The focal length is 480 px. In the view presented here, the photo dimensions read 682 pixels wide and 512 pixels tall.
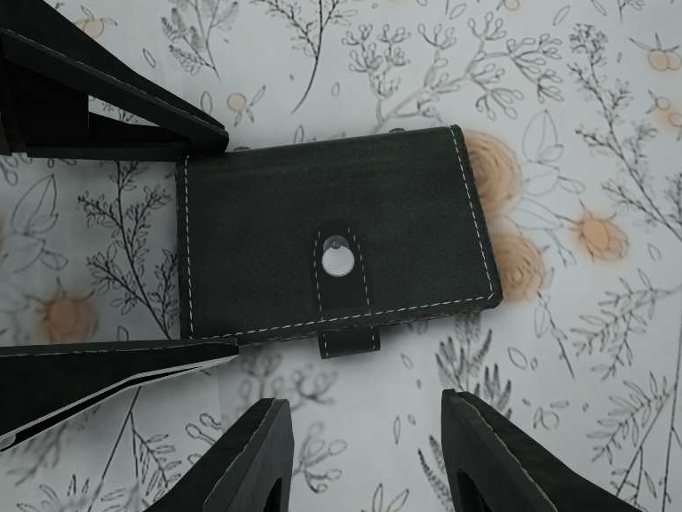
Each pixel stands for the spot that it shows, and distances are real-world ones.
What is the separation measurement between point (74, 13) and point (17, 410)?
7.35 inches

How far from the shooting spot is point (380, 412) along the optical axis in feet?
0.549

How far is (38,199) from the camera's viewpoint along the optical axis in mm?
193

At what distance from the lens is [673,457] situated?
0.161 m

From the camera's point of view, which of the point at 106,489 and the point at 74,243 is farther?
the point at 74,243

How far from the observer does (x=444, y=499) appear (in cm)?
15.9

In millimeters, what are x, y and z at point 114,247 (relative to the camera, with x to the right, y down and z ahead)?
(-86, -3, 186)

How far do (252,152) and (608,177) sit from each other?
14.3 centimetres

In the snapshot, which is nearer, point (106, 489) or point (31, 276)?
point (106, 489)

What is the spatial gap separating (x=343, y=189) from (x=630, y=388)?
126 mm

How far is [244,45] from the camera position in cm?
21.2

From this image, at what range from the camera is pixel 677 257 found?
18.1cm

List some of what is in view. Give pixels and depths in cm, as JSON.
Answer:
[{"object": "card holder", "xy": [355, 209], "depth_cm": 16.7}]

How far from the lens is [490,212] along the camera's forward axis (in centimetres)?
18.8

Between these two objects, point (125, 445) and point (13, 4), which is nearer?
point (13, 4)

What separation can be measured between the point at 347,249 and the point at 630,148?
0.132 meters

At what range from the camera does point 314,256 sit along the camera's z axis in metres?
0.161

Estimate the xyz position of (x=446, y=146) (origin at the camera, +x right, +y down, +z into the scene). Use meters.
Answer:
(0.039, -0.041, 0.174)
